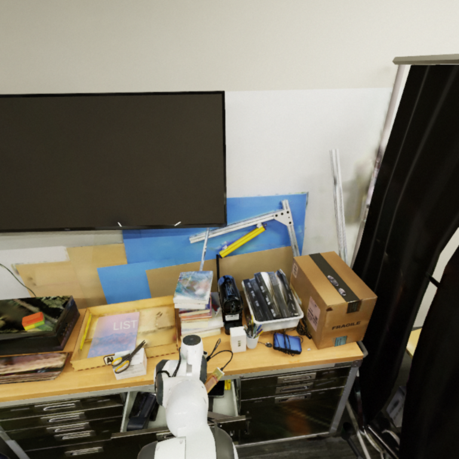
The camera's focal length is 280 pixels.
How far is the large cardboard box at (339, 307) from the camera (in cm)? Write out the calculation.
True span ≈ 49.0 cm
Opposite edges: (317, 253), (353, 341)
Span in the image = √((353 - 317)² + (341 - 253)²) = 95 px
Depth = focal length · true span / span in the image = 280 · 49.0 / 95 = 144.4 cm
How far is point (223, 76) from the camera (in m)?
1.447
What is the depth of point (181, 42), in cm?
135.3
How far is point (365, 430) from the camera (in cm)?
195.5
